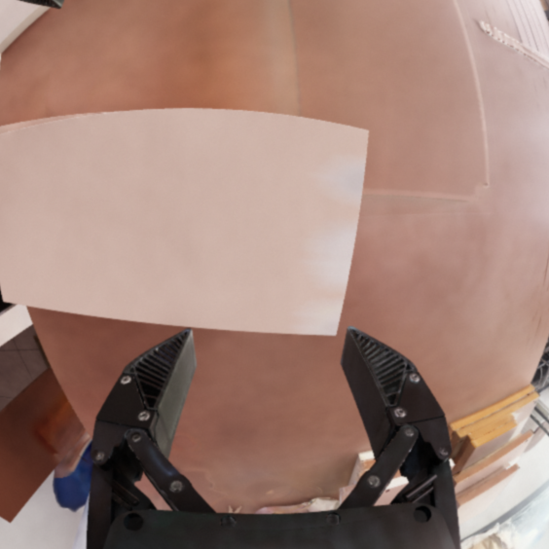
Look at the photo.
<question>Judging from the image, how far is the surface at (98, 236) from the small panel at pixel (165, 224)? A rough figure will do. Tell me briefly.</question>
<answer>Straight line: 2 in.</answer>
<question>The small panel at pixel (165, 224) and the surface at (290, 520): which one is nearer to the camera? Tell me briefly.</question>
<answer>the surface at (290, 520)</answer>
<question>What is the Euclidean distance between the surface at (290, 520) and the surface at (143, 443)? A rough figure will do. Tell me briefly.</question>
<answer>They're about 2 in apart.</answer>
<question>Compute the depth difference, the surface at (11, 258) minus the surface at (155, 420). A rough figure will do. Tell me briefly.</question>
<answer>3 in farther.</answer>
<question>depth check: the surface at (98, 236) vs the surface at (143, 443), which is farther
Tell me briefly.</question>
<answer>It's the surface at (98, 236).</answer>
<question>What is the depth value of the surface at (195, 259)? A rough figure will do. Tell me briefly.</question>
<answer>It's 7 in away.</answer>
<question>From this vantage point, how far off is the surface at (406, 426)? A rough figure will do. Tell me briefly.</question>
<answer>3 in or so.</answer>
